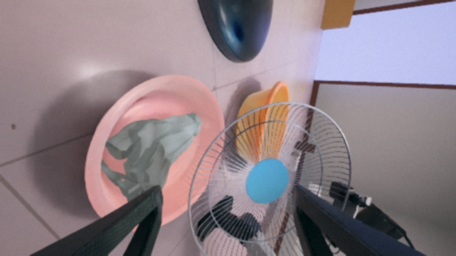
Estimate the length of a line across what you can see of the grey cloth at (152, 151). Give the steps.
Physical size ≈ 18.9 cm
Endpoints: (111, 182), (199, 116)
Size in pixels = sqrt((199 - 111)^2 + (182 - 116)^2) = 110 px
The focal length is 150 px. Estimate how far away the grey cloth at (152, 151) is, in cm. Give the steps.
Distance from the camera = focal length * physical size / size in pixels = 150 * 18.9 / 110 = 25.8 cm
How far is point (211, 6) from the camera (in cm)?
33.9
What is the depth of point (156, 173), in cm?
24.5
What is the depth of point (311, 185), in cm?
165.7
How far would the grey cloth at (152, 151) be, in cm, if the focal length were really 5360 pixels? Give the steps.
Distance from the camera = focal length * physical size / size in pixels = 5360 * 18.9 / 110 = 920.9 cm
